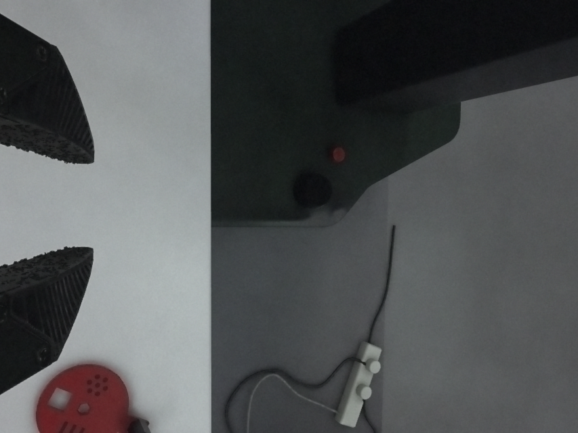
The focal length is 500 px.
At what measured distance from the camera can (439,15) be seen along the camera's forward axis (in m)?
0.717

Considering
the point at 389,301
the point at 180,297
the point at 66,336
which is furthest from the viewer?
the point at 389,301

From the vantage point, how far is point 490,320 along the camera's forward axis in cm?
159.2

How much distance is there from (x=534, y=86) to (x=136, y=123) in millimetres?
1618

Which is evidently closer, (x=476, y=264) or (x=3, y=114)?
(x=3, y=114)

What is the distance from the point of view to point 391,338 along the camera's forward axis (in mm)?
1426

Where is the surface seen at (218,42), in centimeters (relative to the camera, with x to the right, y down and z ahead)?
(-12.0, -29.5, 85.1)

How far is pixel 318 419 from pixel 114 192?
1151 millimetres

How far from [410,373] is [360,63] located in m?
0.948

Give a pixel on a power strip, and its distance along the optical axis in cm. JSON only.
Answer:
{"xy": [367, 364], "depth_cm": 133.3}

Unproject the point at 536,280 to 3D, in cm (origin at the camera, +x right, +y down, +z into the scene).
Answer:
(80.6, 20.9, 167.8)

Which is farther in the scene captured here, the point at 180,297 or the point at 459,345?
the point at 459,345

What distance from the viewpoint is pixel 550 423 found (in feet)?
5.677

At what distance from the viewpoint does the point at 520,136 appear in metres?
1.624

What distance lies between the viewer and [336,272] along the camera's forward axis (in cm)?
134.0

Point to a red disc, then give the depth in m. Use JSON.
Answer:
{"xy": [108, 419], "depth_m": 0.337}

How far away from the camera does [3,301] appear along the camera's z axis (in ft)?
0.410

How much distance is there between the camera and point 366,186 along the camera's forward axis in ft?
3.278
